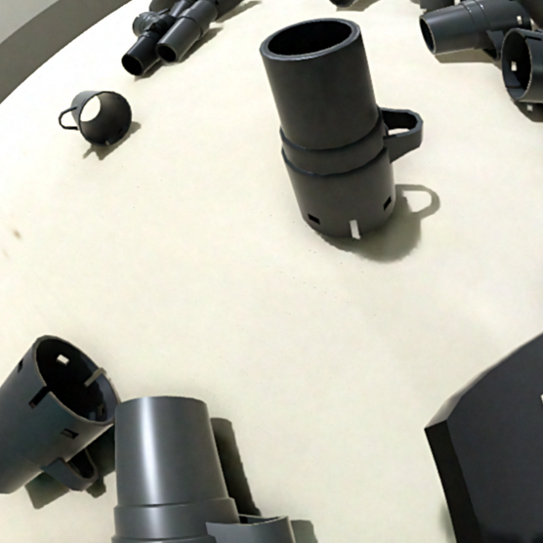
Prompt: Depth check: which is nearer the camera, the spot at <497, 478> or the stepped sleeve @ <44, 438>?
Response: the spot at <497, 478>

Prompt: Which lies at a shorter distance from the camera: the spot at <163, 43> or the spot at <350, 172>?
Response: the spot at <350, 172>

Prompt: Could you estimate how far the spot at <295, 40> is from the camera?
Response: 0.055 meters

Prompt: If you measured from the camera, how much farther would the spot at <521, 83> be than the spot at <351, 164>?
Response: 0.024 meters

